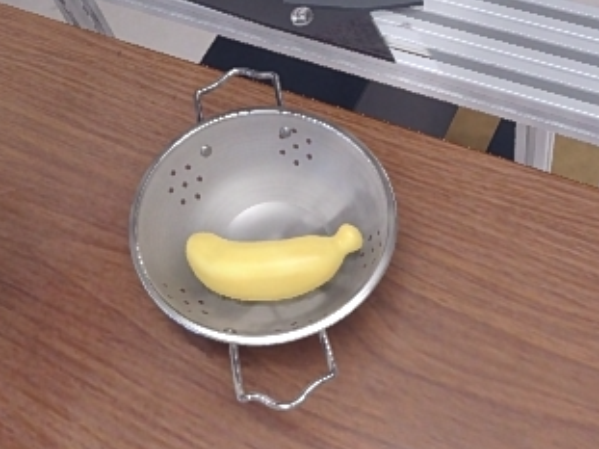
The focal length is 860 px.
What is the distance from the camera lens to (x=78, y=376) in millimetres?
352

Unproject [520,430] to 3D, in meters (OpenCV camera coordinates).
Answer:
(0.081, 0.075, 0.304)

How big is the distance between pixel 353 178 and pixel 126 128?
12.4cm

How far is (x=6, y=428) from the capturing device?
1.137 feet

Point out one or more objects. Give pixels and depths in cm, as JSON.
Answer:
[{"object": "silver metal colander", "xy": [307, 193], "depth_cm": 36.2}, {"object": "yellow banana", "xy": [260, 282], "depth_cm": 32.9}]

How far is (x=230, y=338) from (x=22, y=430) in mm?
102

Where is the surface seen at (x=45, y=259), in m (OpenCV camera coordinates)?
(-0.111, 0.016, 0.384)

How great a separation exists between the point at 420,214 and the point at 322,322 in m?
0.079

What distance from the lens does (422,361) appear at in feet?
1.067

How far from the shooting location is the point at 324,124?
345 mm

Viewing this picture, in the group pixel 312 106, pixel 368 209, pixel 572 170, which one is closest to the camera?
pixel 368 209

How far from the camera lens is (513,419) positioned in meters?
0.307

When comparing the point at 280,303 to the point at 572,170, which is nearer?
the point at 280,303

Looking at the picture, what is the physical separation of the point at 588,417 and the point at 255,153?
6.72 inches

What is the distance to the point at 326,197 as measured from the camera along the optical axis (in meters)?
0.358

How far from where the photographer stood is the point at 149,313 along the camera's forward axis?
360mm

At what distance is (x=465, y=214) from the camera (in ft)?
1.159
